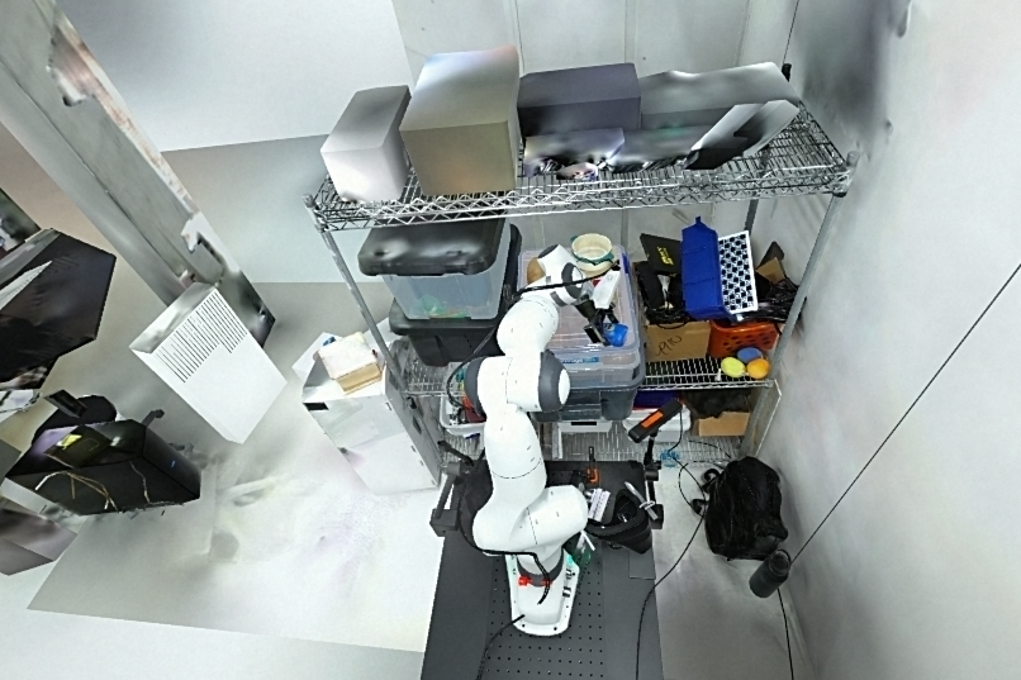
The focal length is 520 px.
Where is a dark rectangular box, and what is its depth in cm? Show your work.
Position in the image: (584, 90)
Endpoints: (516, 111), (640, 93)
Span in pixels = sqrt((640 - 516)^2 + (111 - 93)^2) = 125 px
True span: about 32.4 cm
Distance from the camera = focal length * true span / span in pixels = 520 * 32.4 / 125 = 134.8 cm
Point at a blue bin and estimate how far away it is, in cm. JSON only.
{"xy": [702, 291], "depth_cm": 169.7}
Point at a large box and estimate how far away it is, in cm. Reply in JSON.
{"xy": [469, 103], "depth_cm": 125.2}
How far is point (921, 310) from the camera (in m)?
1.101
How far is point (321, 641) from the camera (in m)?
2.018
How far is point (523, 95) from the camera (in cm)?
140.5
